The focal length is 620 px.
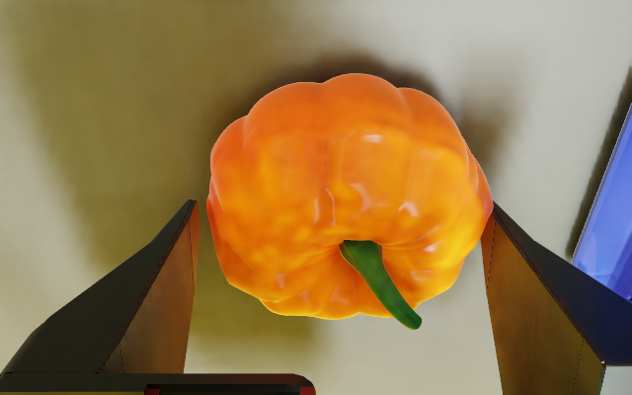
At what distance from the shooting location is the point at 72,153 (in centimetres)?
19.4

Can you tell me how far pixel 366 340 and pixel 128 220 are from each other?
0.121 metres

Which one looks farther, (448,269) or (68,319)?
(448,269)

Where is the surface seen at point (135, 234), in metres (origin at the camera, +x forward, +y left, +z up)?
(0.223, 0.065, -0.013)

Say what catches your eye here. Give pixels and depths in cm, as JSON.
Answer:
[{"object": "orange pumpkin", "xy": [378, 165], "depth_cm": 14.7}]

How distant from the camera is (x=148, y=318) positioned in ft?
0.464

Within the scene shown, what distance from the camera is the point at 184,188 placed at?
8.08 inches

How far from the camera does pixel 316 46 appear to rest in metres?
0.166

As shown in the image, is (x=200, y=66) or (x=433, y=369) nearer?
(x=200, y=66)

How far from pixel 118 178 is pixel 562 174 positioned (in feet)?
0.477

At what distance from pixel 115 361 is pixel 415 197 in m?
0.078

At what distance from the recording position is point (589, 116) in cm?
18.3

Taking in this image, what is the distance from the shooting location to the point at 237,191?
15.8cm

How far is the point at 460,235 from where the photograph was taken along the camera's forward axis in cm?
16.4

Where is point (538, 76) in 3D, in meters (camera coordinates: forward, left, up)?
(0.173, -0.063, 0.034)

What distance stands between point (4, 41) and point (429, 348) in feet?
0.692

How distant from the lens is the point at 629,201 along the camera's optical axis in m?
0.205

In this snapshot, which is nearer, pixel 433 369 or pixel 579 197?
pixel 579 197
